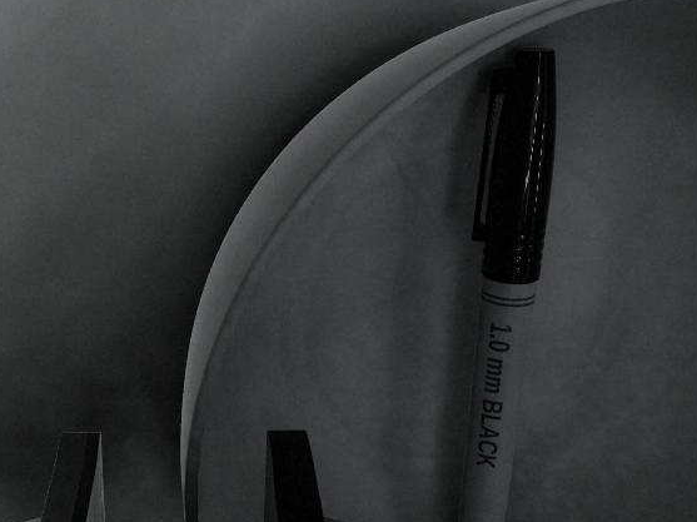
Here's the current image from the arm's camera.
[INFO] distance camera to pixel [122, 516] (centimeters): 23.3
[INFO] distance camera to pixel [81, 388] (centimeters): 21.7
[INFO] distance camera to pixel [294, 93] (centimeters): 21.1
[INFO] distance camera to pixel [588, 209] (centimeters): 24.5
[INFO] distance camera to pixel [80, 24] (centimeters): 18.9
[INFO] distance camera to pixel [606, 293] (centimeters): 25.7
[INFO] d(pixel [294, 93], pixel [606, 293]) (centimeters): 10.2
